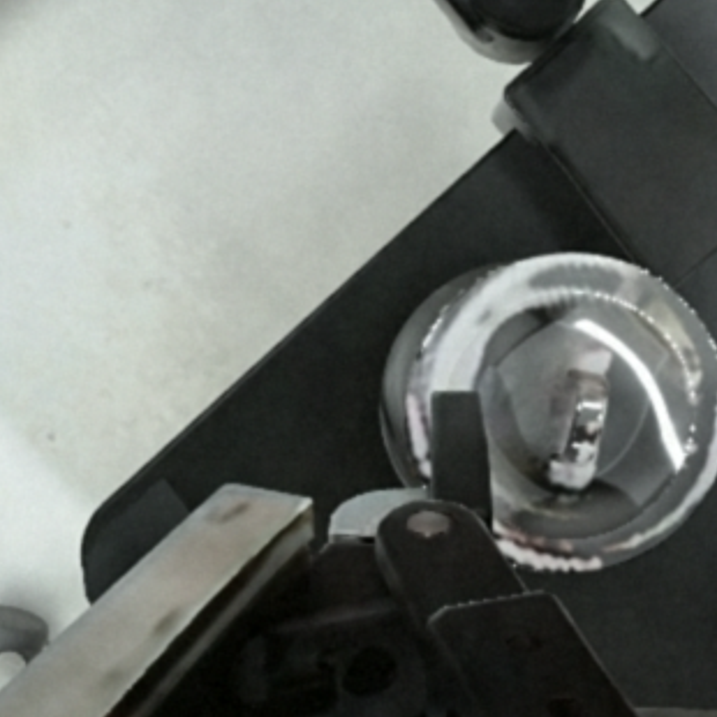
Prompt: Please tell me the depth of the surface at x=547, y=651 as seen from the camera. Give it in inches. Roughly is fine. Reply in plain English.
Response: Looking through the camera, the surface at x=547, y=651 is about 4 inches away.

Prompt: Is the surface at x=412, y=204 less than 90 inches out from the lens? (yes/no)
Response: Yes.

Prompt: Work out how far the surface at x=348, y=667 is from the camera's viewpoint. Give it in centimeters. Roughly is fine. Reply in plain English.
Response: The surface at x=348, y=667 has a depth from the camera of 12 centimeters.

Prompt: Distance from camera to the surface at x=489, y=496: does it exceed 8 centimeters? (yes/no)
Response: Yes.

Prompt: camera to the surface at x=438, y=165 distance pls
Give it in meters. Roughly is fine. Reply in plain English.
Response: The surface at x=438, y=165 appears at a camera distance of 1.03 meters.

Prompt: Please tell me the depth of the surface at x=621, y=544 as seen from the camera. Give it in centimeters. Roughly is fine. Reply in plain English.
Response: Looking through the camera, the surface at x=621, y=544 is about 19 centimeters away.

